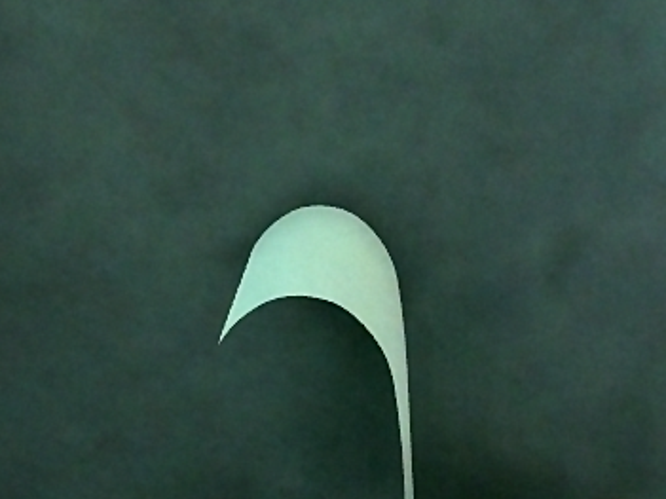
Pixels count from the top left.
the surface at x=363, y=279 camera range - 8.2 cm
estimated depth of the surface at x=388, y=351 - 7.9 cm
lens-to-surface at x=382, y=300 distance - 8.4 cm
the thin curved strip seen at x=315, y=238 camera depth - 8.5 cm
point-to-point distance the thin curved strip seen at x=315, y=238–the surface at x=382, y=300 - 0.9 cm
